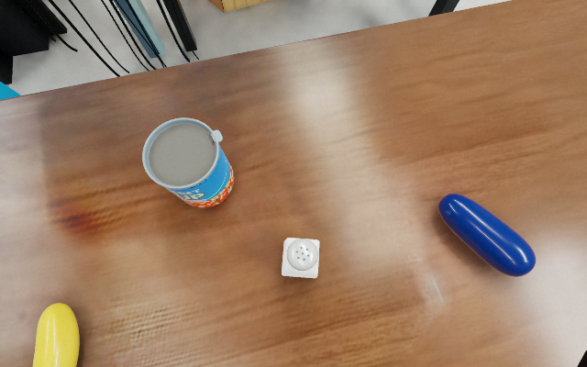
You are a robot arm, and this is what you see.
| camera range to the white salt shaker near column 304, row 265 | 26cm |
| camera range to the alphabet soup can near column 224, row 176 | 31cm |
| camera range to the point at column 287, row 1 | 137cm |
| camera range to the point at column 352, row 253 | 34cm |
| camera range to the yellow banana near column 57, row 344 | 28cm |
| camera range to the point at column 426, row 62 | 40cm |
